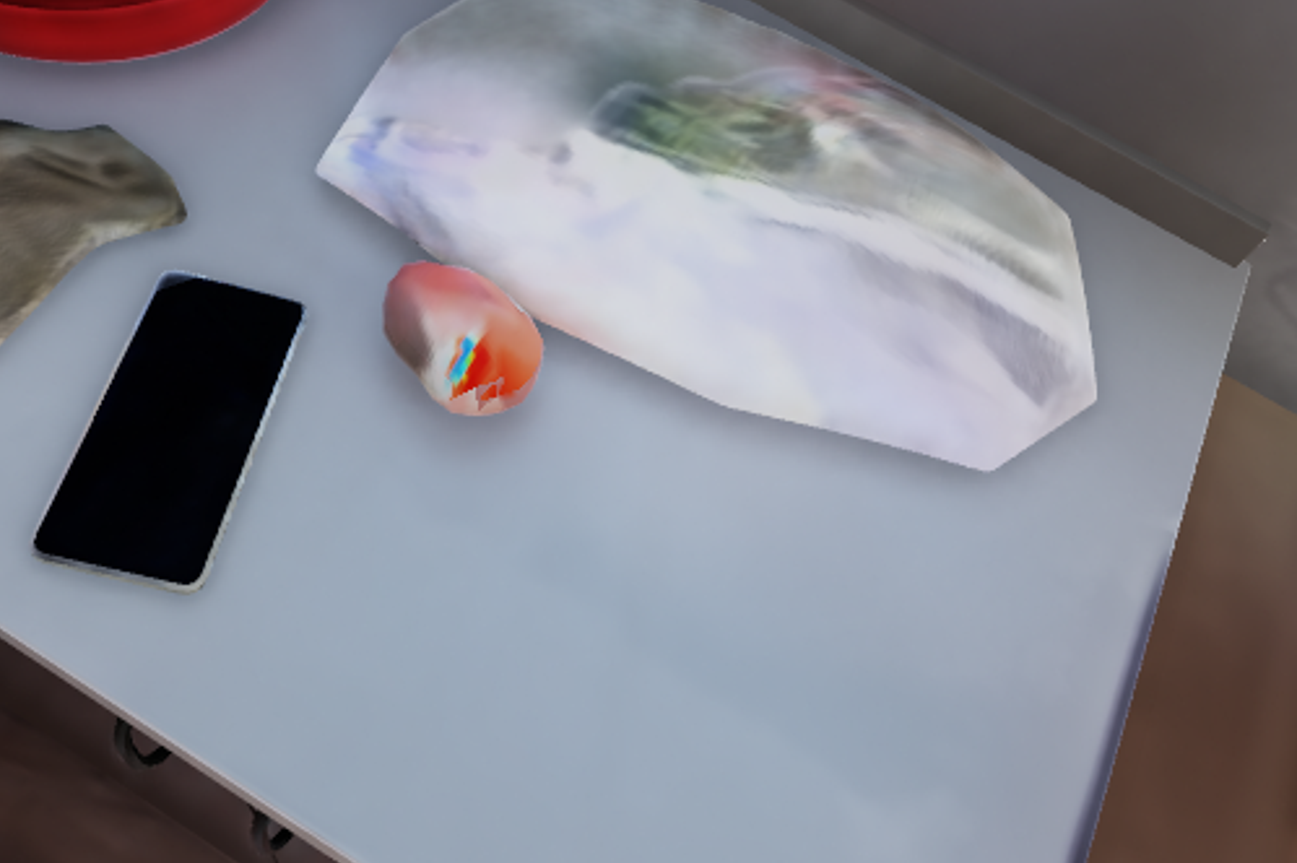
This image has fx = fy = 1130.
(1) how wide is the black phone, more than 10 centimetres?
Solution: nope
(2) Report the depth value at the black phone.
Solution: 55.9 centimetres
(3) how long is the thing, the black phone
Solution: 15.8 centimetres
